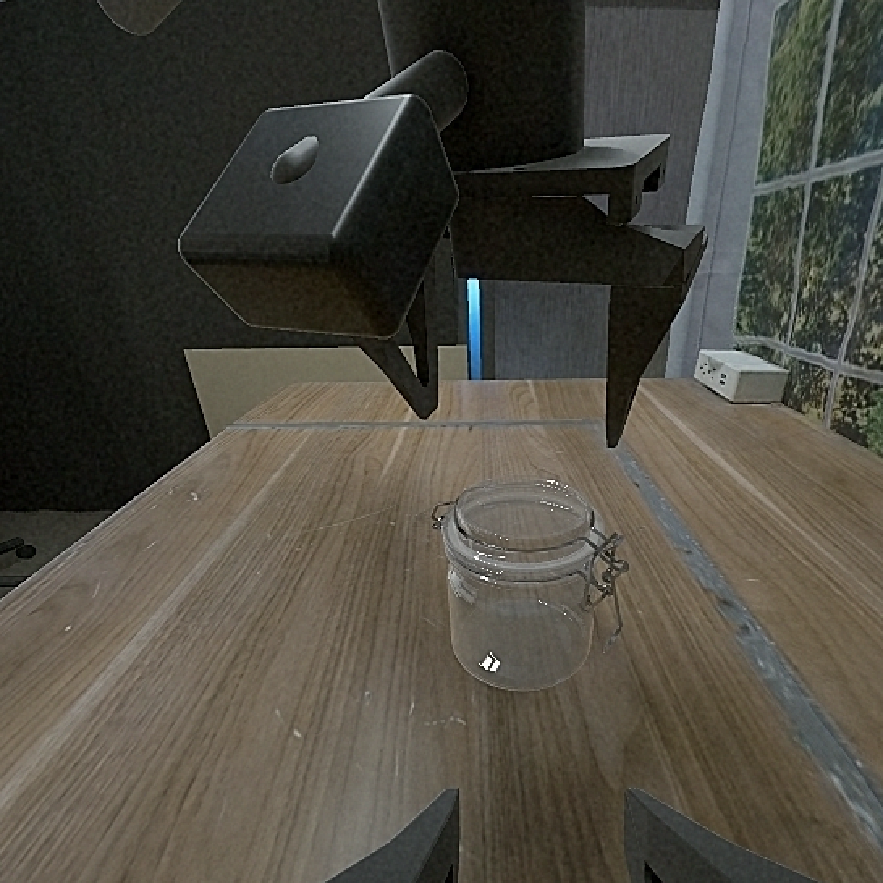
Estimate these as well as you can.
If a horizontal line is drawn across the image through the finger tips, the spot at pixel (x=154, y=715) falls above it.
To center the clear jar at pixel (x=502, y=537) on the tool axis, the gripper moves 8mm to the left and 45mm up.
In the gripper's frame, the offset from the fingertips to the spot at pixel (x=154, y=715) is 178mm to the left, 45mm down and 130mm forward.
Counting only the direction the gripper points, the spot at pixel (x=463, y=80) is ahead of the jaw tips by 34mm.
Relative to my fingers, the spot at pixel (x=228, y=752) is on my left.
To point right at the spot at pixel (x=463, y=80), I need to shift 18mm to the left and 173mm up.
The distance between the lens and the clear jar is 214mm.
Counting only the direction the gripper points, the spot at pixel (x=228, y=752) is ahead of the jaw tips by 112mm.
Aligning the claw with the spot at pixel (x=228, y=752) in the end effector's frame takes 132mm to the left and 53mm down.
